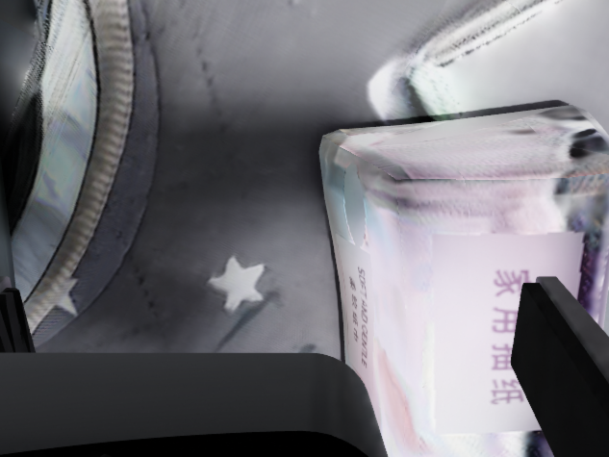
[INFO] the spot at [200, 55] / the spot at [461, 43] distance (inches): 4
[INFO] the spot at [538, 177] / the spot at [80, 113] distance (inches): 6
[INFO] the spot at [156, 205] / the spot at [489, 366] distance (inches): 5
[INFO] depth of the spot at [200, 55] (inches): 9
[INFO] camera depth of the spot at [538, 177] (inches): 7
